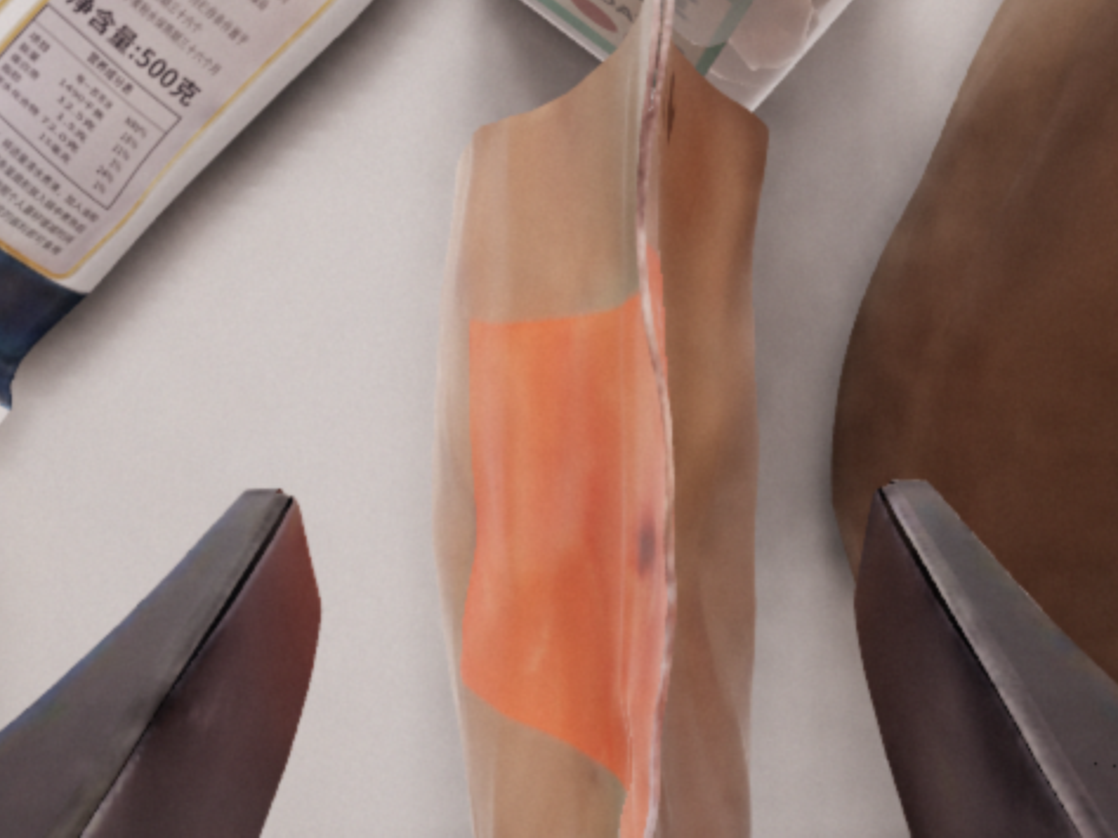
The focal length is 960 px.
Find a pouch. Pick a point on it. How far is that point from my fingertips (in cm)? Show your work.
Where the fingertips would meet: at (596, 549), depth ≈ 11.6 cm
Pouch: at (642, 600), depth ≈ 11.4 cm
Ahead = object depth − fingertip depth = 11.4 − 11.6 = -0.2 cm
Right of the fingertips ≈ 0.6 cm
Down from the fingertips ≈ 0.6 cm
Distance = √(ahead² + right² + down²) = √((-0.2)² + 0.6² + 0.6²) = 0.9 cm
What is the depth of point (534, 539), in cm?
14.1
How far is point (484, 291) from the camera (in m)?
0.150
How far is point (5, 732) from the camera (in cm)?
7.8
